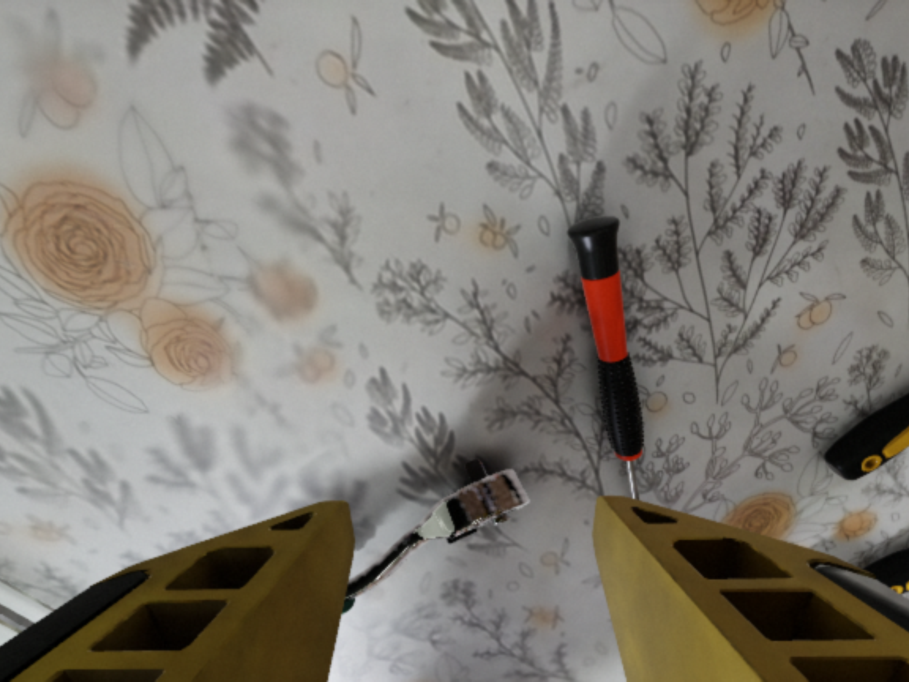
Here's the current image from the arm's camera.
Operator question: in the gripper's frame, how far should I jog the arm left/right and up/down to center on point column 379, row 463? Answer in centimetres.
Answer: 3.6 cm left, 4.0 cm down
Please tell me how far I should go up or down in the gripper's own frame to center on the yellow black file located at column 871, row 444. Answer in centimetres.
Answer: 3.8 cm down
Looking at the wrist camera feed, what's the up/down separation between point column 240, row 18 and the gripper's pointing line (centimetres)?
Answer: 10.3 cm up
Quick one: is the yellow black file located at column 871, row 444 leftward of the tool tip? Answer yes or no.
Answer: no
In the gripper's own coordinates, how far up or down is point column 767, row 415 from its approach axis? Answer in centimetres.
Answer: 3.0 cm down
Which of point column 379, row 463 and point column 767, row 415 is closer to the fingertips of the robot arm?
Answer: point column 379, row 463
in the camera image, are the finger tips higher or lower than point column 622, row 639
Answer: higher
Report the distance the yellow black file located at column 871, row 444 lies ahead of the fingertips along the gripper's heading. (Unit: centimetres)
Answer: around 8.0 cm
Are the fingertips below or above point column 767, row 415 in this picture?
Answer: below
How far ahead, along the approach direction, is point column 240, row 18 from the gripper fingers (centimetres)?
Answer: around 6.4 cm
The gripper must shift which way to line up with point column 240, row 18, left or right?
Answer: left
